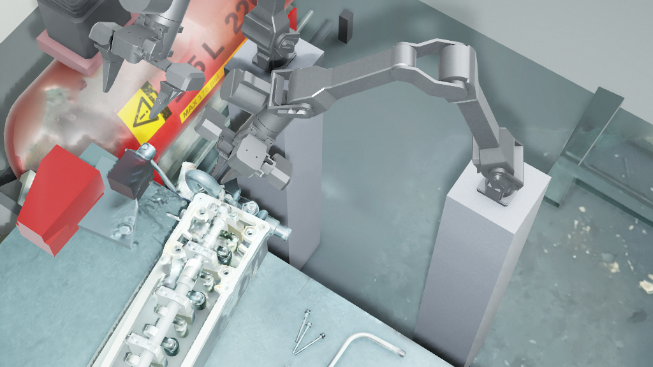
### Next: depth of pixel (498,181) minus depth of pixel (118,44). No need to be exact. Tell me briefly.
It's 0.3m farther away.

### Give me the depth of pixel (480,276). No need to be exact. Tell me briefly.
That's 2.1m.

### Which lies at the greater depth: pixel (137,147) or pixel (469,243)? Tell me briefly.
Pixel (137,147) lies farther out.

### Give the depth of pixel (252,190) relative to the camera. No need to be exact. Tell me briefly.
Approximately 2.5m.

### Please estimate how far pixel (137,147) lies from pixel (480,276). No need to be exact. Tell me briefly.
Close to 0.9m.

